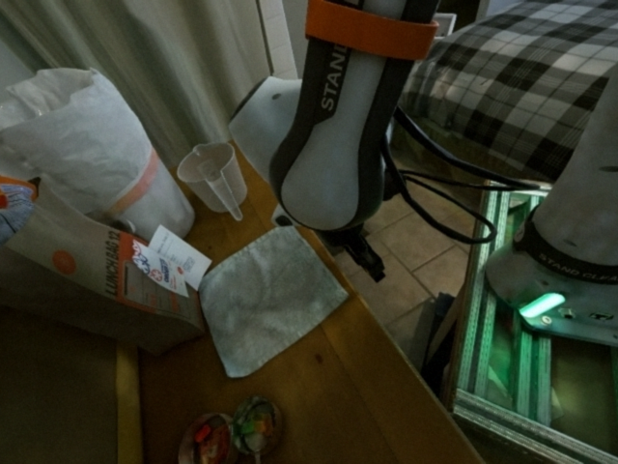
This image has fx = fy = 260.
how about the cloth near (241, 308), is it farther than 10 inches from the camera
Yep
how about the white trash container near (60, 145), is it farther than 20 inches from the camera
Nope
how about the clear plastic measuring pitcher near (218, 183), is it farther than 46 inches from the camera
Nope
how about the metal cups near (238, 440), is it farther than 8 inches from the camera
Yep
how about the spot at (358, 345), is it farther than 6.6 inches from the camera
Yep
